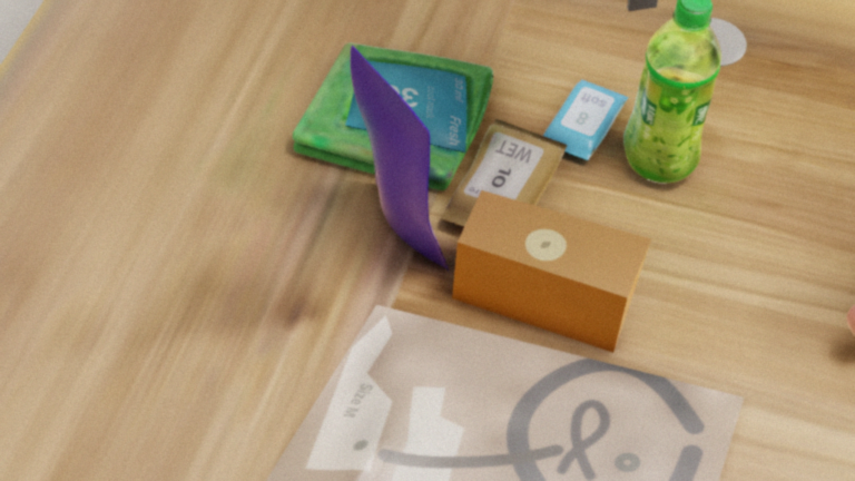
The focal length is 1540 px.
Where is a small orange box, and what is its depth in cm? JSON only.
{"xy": [523, 266], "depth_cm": 125.8}
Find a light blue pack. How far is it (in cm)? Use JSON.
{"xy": [598, 113], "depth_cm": 144.0}
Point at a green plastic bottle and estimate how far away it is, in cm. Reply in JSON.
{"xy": [682, 81], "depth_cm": 130.3}
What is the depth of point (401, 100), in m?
1.213
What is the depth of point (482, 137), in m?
1.444
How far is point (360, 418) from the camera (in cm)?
124.3
